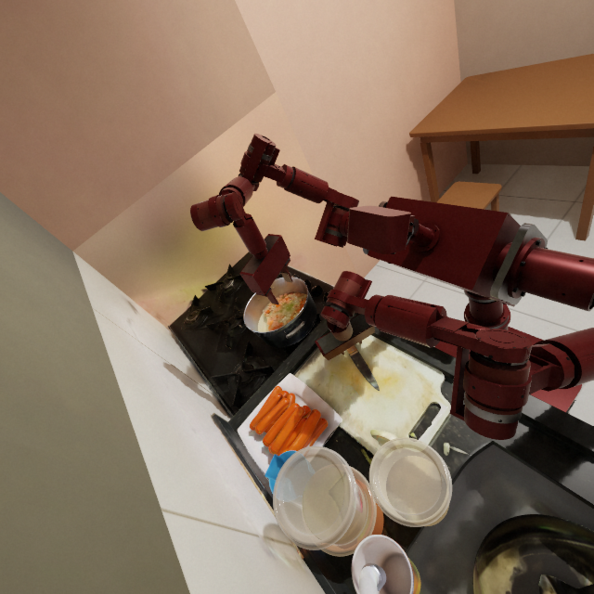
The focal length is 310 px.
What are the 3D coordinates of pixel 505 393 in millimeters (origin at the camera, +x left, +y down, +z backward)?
(-265, 123, -396)

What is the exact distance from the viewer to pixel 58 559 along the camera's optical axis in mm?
215

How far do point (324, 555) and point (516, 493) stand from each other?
420 mm

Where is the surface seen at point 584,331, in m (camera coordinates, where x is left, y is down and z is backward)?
(-0.446, 0.054, -0.483)

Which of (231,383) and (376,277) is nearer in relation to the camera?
(231,383)

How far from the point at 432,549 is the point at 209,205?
2.788 feet

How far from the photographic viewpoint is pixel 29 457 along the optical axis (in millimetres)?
266

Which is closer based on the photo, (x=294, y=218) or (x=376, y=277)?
(x=294, y=218)

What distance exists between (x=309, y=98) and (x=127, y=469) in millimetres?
1888

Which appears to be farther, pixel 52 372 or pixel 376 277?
pixel 376 277

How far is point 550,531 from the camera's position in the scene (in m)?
0.588

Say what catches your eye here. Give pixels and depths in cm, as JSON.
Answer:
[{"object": "white cutting board", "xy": [362, 400], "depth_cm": 77.9}, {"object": "sausage", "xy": [313, 417], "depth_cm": 75.6}, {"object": "metal pot", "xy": [299, 327], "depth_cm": 97.3}, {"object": "knife", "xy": [355, 357], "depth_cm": 86.3}, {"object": "white plate", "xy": [333, 417], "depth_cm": 76.8}]

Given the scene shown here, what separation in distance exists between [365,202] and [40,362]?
7.103 ft

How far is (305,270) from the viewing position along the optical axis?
212.0 cm

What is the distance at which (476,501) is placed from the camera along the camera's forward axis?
0.671 metres

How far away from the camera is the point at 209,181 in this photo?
1.535 metres

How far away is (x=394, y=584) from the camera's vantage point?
1.773 feet

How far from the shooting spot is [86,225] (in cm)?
129.4
